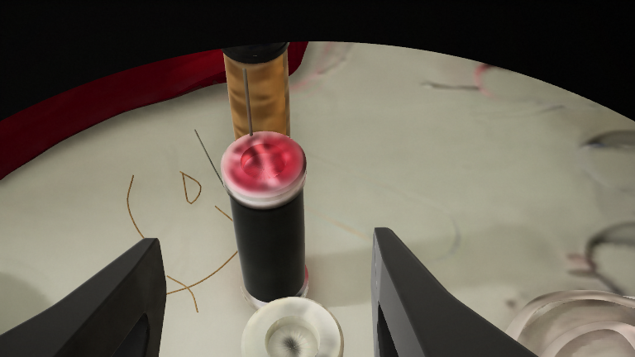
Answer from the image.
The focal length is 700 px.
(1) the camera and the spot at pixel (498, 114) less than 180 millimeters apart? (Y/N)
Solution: N.
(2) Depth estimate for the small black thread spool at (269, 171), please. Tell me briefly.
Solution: Approximately 160 millimeters.
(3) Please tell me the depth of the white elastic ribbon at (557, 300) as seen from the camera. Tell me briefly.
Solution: Somewhere near 194 millimeters.
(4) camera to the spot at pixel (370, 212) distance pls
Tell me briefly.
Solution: Close to 219 millimeters.
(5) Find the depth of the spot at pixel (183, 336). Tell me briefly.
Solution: I'd estimate 193 millimeters.
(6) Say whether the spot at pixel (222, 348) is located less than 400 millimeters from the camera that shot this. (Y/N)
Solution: Y.
